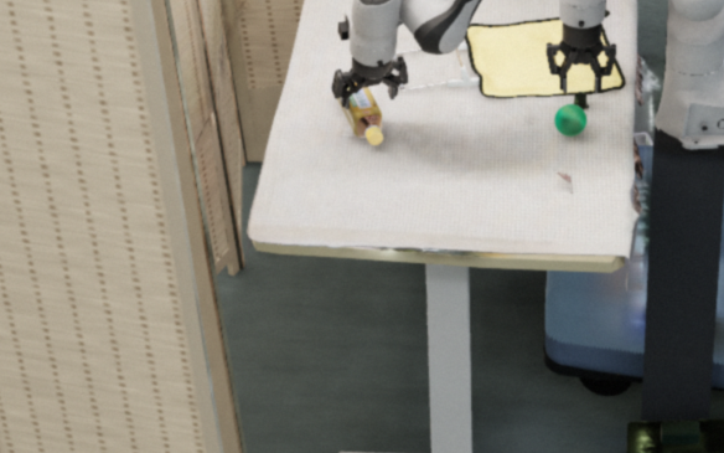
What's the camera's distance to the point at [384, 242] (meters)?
4.06

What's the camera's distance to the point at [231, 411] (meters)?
4.47

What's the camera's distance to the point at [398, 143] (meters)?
4.32

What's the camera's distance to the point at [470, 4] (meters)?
4.07

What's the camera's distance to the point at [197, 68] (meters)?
4.90

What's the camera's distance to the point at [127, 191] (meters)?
3.85

